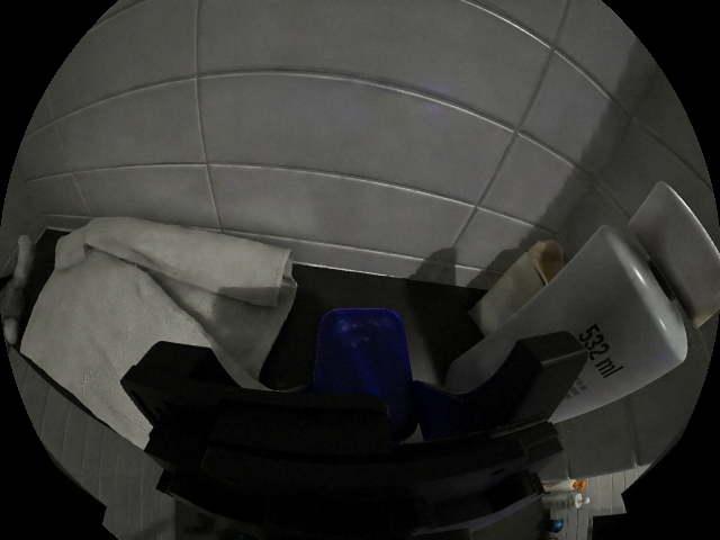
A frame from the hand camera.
Prompt: Is point (268, 152) more in the foreground than point (586, 356)? Reply YES or NO.
Response: NO

Prompt: Is point (262, 56) more in the foreground than point (268, 350)? Reply YES or NO.
Response: YES

Prompt: Is point (245, 59) more in the foreground than point (361, 243)? Reply YES or NO.
Response: YES

Prompt: Is the gap between the camera and point (363, 63) smaller than 200 mm? Reply YES or NO.
Response: YES

